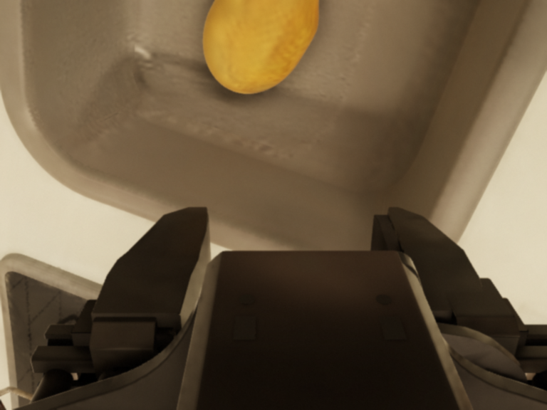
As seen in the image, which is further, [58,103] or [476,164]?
[58,103]

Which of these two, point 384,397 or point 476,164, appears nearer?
point 384,397

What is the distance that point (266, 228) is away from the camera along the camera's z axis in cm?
21.5

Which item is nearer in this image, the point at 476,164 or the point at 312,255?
the point at 312,255

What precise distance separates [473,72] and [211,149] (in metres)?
0.12

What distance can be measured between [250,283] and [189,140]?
20.3 centimetres

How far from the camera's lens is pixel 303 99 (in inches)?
9.99

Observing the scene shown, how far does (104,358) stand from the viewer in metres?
0.10

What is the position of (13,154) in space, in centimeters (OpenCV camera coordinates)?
(-11.0, -2.2, 23.2)

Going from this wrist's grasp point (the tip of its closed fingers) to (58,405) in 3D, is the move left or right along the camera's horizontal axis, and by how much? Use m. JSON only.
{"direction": "left", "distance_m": 0.038}

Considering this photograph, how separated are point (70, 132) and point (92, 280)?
7.2 centimetres

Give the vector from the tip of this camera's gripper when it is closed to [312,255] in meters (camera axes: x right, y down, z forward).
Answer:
(0.000, -0.005, -0.073)

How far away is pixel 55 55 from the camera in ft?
0.71

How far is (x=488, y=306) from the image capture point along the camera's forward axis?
9.8 centimetres

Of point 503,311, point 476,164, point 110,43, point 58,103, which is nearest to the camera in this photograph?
point 503,311

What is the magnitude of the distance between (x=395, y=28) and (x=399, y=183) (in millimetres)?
66

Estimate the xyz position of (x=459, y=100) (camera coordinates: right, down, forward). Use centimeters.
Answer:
(6.5, -3.7, 19.1)

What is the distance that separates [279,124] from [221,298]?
20.6 cm

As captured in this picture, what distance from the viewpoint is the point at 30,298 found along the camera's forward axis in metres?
0.27

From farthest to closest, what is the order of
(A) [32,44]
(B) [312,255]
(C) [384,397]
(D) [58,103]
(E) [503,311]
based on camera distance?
1. (D) [58,103]
2. (A) [32,44]
3. (E) [503,311]
4. (B) [312,255]
5. (C) [384,397]

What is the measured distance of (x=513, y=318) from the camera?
9.6 cm

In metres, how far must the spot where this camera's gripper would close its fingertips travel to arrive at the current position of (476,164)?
0.07

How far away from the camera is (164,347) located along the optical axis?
9.8cm

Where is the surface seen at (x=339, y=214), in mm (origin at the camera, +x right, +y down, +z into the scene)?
(28, 4, 236)

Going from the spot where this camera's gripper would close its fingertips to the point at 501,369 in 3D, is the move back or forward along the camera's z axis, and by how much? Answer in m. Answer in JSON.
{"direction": "back", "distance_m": 0.056}

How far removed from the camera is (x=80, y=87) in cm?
23.6
